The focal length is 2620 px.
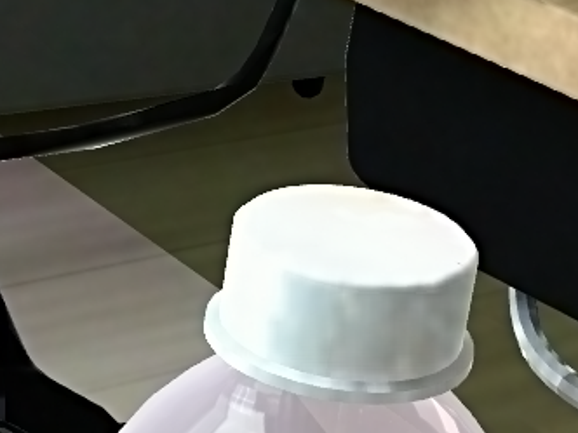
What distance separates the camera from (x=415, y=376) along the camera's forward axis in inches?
11.45

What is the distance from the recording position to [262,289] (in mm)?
289

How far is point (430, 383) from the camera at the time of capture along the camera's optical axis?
0.291m

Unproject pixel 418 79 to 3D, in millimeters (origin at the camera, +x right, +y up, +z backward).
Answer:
(44, 47, -895)

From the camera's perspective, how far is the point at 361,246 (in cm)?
29.2

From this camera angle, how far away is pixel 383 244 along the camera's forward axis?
29.4 cm

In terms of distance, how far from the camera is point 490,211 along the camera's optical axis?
88.7cm

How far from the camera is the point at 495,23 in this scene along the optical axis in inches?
32.70

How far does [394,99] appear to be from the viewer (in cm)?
90.4

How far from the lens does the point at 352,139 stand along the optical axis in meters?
0.921
